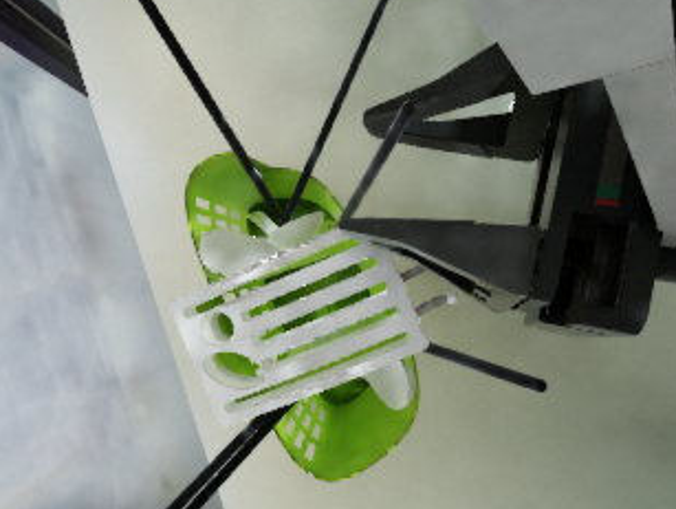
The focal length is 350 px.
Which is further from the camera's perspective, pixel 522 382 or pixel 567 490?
pixel 567 490

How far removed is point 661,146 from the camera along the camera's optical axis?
0.241 feet

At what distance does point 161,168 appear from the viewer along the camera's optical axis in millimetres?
385

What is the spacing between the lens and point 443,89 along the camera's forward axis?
0.14m

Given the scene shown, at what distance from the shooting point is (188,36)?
390mm

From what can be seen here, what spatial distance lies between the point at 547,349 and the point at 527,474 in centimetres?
13.3

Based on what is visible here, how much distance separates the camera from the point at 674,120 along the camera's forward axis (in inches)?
2.67

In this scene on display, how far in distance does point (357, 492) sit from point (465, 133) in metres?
0.37

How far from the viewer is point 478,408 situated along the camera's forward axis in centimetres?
36.4

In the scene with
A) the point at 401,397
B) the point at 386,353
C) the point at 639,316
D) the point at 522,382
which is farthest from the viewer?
the point at 401,397

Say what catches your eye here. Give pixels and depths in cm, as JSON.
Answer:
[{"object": "white spoon", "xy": [280, 239], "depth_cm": 23.2}]

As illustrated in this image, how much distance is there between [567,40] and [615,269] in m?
0.07

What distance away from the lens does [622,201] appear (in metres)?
0.10

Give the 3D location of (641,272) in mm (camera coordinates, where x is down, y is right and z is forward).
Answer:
(6, 77, 96)

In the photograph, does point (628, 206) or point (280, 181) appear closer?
point (628, 206)

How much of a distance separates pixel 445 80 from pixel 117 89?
0.40m

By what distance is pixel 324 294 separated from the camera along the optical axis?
7.12 inches

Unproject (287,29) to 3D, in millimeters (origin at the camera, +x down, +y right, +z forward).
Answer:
(-229, -57, 387)
